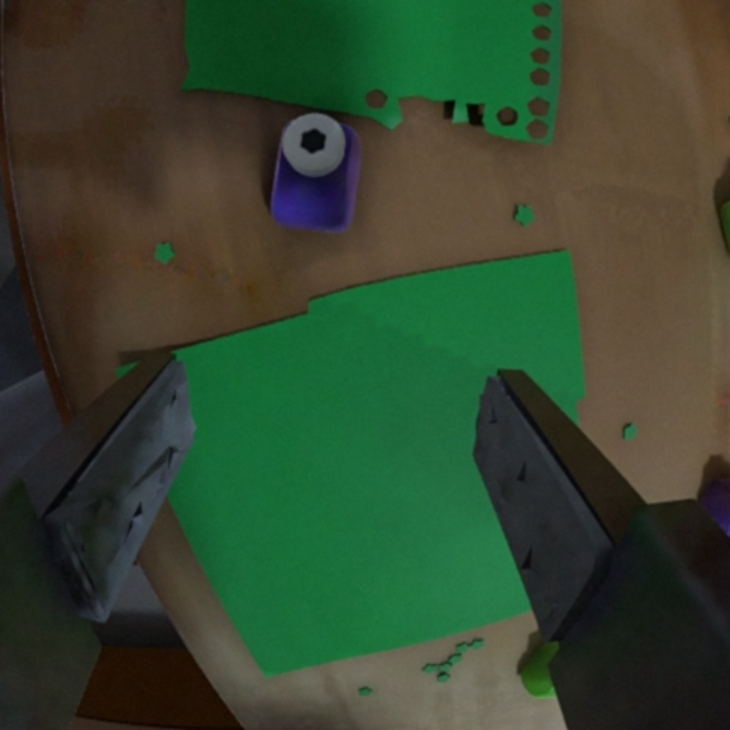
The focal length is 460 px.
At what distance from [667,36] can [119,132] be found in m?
0.21

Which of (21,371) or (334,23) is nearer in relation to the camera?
(334,23)

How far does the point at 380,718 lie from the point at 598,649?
23.0cm

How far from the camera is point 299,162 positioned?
0.338 feet

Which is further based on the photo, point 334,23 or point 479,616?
point 479,616

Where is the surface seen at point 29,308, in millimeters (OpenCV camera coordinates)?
(-145, -25, 159)

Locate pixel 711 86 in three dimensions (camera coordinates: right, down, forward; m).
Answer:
(0.147, -0.117, 0.127)

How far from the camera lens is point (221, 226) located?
13.5cm

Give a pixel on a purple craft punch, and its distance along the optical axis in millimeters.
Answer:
(323,196), 115 millimeters

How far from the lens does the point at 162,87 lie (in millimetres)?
122

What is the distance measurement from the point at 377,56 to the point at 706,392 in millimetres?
184

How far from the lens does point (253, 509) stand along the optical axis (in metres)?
0.16

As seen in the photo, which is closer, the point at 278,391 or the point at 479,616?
the point at 278,391

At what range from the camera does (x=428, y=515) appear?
160mm

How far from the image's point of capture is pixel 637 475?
0.16 metres

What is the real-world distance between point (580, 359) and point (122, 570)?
15.1cm

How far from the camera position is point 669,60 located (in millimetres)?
125

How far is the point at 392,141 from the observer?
0.431 feet
